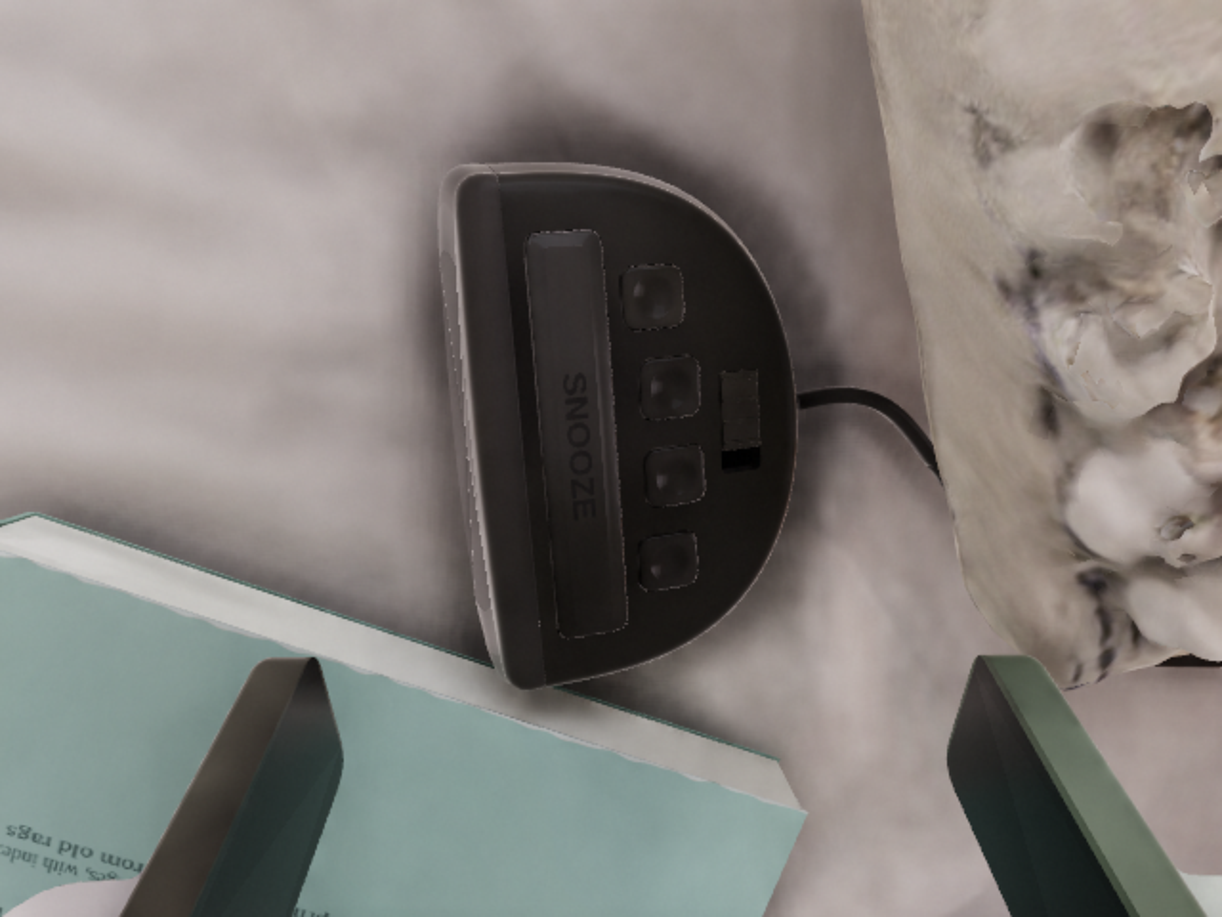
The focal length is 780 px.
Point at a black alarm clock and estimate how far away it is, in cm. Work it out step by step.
Position in the image: (682, 342)
Opposite edges: (602, 166), (647, 662)
Size in pixels = sqrt((647 - 602)**2 + (662 - 166)**2) = 498 px
True size ~ 8.8 cm
Distance = focal length * true size / size in pixels = 780 * 8.8 / 498 = 13.8 cm
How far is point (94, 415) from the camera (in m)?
0.157
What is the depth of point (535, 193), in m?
0.126
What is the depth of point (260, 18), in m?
0.151
